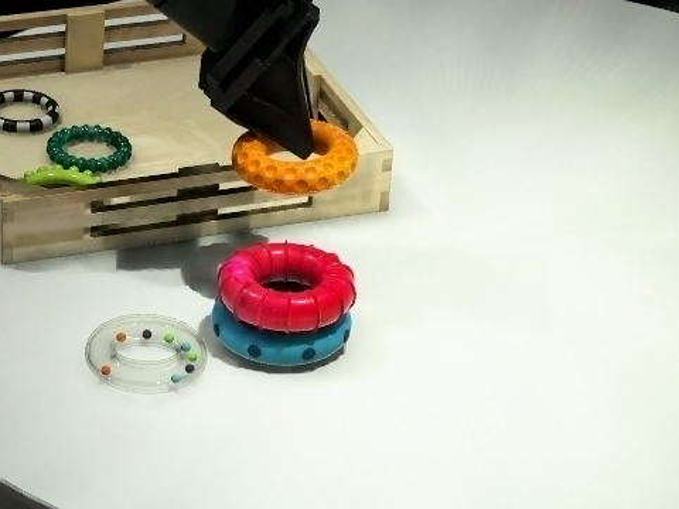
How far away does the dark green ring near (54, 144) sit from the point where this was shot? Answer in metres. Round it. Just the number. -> 2.7
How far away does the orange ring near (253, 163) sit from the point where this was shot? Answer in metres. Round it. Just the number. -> 2.5
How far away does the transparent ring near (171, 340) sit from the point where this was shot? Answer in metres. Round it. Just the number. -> 2.5
